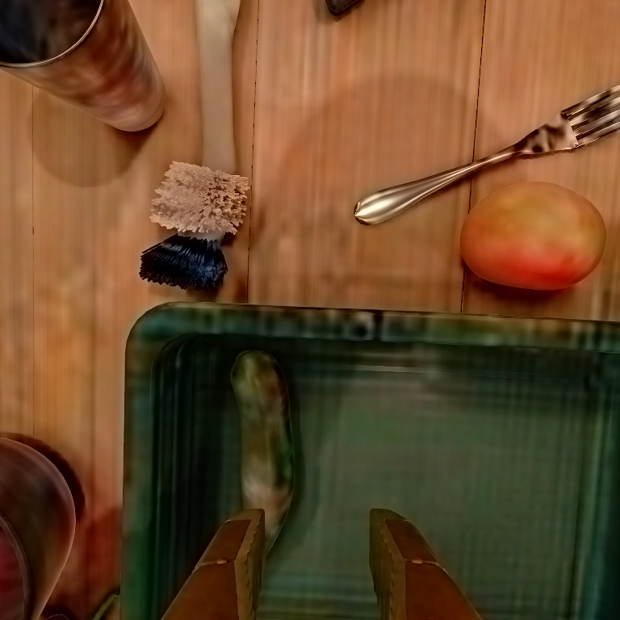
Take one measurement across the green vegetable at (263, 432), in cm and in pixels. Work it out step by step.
Physical size ≈ 12.7 cm
Endpoints: (256, 350), (274, 541)
Size in the image = sqrt((274 - 256)^2 + (541 - 350)^2) = 192 px
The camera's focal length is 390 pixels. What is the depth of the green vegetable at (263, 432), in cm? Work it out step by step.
Depth = focal length * physical size / size in the image = 390 * 12.7 / 192 = 25.8 cm
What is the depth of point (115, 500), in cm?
28.4
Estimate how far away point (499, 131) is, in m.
0.264
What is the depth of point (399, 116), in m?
0.263
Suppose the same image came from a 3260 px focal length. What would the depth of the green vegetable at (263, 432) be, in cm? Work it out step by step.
Depth = focal length * physical size / size in the image = 3260 * 12.7 / 192 = 215.6 cm
